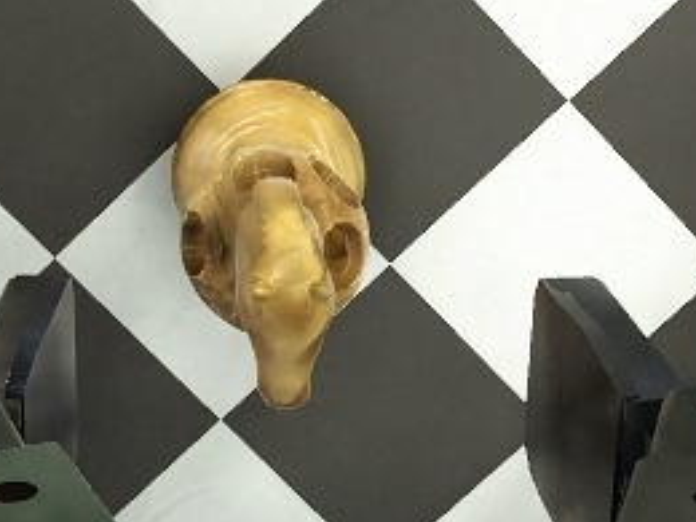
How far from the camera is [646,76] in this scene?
0.269 m

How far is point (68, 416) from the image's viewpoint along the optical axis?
166mm

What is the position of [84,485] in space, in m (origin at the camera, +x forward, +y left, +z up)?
(0.101, 0.016, -0.014)

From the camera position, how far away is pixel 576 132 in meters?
0.270

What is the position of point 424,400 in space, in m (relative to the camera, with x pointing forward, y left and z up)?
(0.281, -0.013, -0.024)

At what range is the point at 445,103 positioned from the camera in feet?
0.877

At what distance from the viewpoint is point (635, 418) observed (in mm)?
141

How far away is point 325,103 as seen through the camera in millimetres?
259

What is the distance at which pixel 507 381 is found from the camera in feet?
0.922

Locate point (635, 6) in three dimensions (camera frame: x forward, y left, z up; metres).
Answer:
(0.265, -0.046, 0.041)

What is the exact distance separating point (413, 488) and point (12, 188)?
86 millimetres

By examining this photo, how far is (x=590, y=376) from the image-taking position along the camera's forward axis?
5.98 inches

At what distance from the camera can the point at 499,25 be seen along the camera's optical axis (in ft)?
0.868
